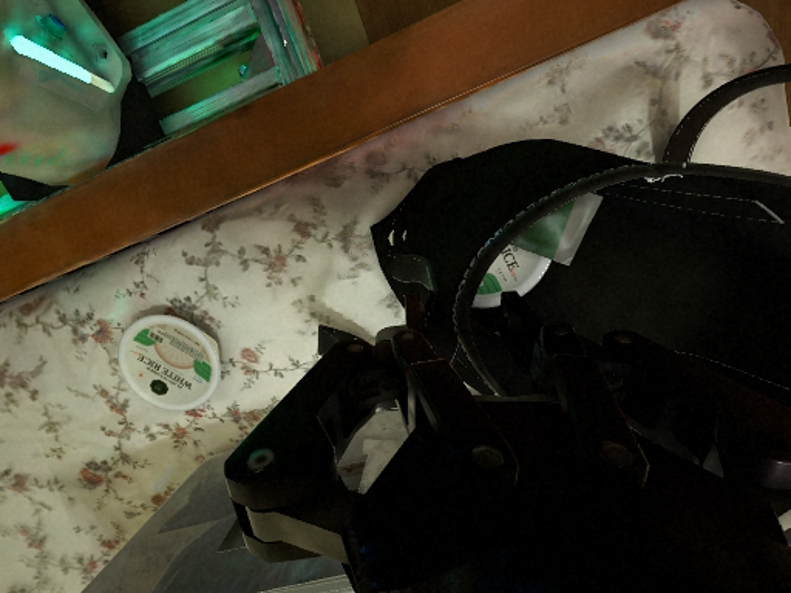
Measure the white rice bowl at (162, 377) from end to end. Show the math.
Real size ≈ 13.4 cm
Opposite edges: (119, 362), (218, 362)
Size in pixels = 218 - 119 = 99 px
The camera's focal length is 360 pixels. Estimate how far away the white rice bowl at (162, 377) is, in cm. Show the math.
Distance from the camera = focal length * real size / size in pixels = 360 * 13.4 / 99 = 48.7 cm
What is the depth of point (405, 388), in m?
0.125
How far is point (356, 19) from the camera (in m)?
0.345
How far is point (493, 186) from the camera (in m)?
0.232
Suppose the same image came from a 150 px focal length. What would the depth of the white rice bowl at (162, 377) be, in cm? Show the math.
Distance from the camera = focal length * real size / size in pixels = 150 * 13.4 / 99 = 20.3 cm
